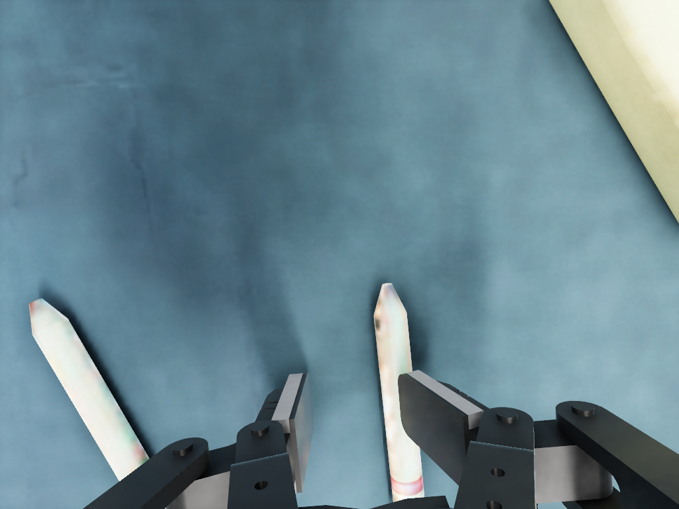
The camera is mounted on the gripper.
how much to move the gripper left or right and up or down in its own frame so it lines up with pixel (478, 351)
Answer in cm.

The gripper should go 4.6 centimetres to the right and 1.5 centimetres up.

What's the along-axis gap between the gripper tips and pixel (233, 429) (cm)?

About 1.0 centimetres, forward only.

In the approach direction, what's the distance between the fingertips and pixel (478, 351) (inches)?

Roughly 0.4 inches ahead of the tips.

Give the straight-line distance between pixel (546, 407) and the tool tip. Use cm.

About 7.4 centimetres from pixel (546, 407).

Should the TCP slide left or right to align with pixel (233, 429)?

Looks like left.

